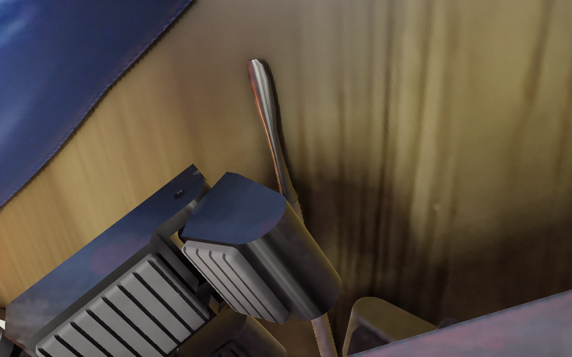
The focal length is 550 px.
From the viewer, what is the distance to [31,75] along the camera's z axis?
154 mm

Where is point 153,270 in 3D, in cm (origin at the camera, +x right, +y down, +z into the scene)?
(-2.6, 1.8, 10.9)

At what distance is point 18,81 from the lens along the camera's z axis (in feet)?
0.509

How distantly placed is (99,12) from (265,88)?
4.6cm

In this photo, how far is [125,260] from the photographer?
0.109 m

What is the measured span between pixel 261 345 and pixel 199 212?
0.249ft

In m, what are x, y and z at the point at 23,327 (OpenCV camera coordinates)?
(-0.052, 0.030, 0.110)

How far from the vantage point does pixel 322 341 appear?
19.0cm

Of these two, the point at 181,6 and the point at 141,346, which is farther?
the point at 181,6

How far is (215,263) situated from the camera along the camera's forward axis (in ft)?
0.332

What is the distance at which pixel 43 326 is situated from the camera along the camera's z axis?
106 mm

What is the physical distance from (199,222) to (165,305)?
0.067 feet

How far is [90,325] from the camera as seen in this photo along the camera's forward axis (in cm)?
10.7

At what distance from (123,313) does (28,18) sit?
0.267 ft

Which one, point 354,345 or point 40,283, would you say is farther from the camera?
point 354,345

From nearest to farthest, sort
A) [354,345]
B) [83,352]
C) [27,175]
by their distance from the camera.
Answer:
[83,352]
[354,345]
[27,175]

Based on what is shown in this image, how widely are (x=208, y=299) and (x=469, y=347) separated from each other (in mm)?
82

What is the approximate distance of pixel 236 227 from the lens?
0.100 m

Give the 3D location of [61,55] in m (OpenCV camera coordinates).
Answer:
(-0.060, -0.033, 0.149)

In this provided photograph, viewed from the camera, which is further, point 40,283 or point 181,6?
point 181,6

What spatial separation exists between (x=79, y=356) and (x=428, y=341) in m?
0.082

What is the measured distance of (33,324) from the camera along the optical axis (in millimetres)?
109

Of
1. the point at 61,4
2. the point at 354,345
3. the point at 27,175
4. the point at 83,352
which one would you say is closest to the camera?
the point at 83,352
